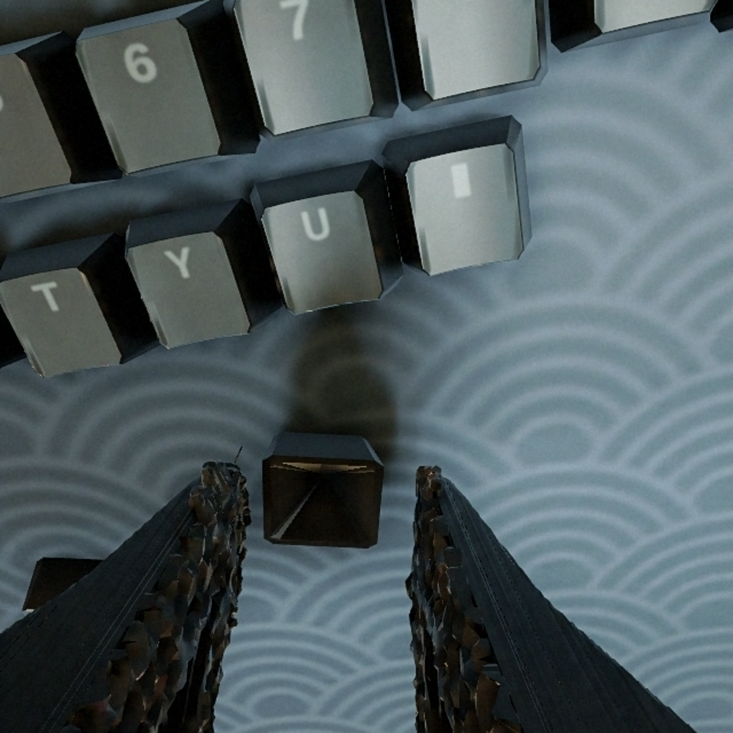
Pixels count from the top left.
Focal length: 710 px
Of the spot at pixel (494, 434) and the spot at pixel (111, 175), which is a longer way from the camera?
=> The spot at pixel (494, 434).
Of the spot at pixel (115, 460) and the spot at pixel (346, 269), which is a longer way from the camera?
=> The spot at pixel (115, 460).
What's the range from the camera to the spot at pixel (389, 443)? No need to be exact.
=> About 12 centimetres.
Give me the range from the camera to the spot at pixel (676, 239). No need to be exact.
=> About 10 centimetres.
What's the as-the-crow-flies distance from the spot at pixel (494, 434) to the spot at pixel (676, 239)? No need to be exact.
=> About 4 centimetres.
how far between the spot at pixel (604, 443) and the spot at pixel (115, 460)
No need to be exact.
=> About 8 centimetres.
